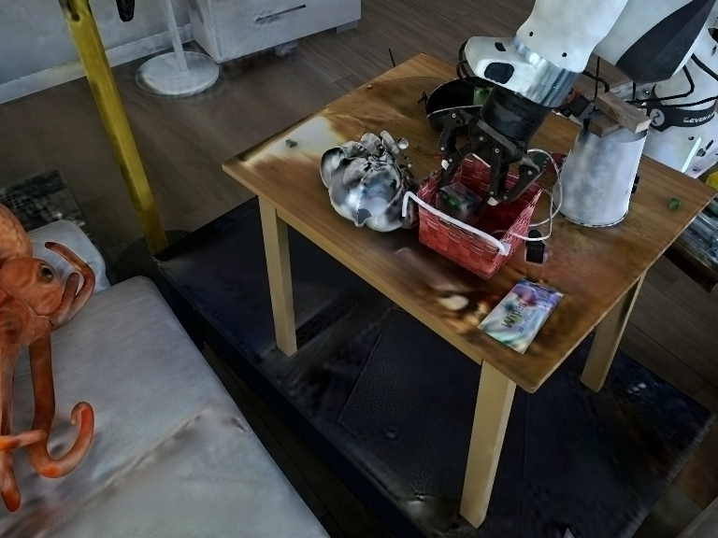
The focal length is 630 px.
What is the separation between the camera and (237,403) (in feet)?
5.848

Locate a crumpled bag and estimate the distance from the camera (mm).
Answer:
[363,171], 884 mm

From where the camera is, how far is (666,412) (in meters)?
1.311

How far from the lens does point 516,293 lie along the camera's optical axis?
820 mm

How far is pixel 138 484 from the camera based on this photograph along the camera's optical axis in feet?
3.922

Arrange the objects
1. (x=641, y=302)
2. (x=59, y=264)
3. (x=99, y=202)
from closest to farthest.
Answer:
(x=59, y=264)
(x=641, y=302)
(x=99, y=202)

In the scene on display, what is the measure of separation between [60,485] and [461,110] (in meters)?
1.008

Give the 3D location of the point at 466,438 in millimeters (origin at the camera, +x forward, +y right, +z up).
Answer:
(1270, 218, -342)

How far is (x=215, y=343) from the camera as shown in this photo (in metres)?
1.736

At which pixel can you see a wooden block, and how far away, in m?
[598, 125], 0.824 m

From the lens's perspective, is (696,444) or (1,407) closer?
(1,407)

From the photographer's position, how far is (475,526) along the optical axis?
1.148m

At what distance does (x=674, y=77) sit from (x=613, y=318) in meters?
0.457

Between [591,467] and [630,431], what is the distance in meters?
0.126

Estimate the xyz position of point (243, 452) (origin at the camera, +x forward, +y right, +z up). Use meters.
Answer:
(1.241, -0.227, -0.362)

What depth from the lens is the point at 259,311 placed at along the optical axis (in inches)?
58.67

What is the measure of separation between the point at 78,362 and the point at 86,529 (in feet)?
1.256

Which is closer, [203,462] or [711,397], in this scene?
[203,462]

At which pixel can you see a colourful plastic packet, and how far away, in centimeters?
(531, 297), 81.6 centimeters

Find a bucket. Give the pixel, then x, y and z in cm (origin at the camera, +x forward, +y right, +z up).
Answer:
[605, 179], at (86.2, 33.7, 12.2)

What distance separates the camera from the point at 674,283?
2.072m
